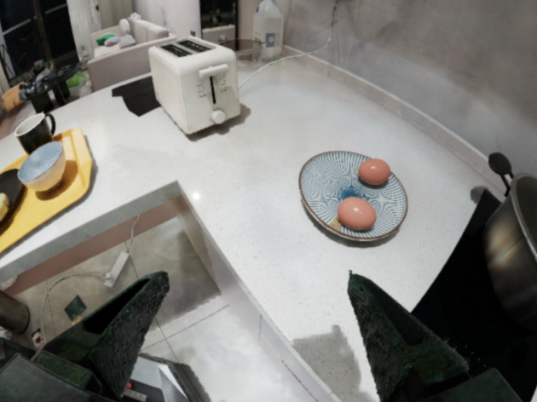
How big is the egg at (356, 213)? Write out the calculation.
Physical size: about 4.4 cm
Edges: (345, 225), (368, 202)
Size in pixels = sqrt((368 - 345)^2 + (225 - 202)^2) = 33 px
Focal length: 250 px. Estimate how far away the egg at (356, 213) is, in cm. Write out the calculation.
Depth = focal length * physical size / size in pixels = 250 * 4.4 / 33 = 33.3 cm
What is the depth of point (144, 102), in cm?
60.8
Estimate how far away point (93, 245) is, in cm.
116.4
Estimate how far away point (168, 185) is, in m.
0.406
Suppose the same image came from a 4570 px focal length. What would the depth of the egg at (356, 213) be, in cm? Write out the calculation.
Depth = focal length * physical size / size in pixels = 4570 * 4.4 / 33 = 609.3 cm
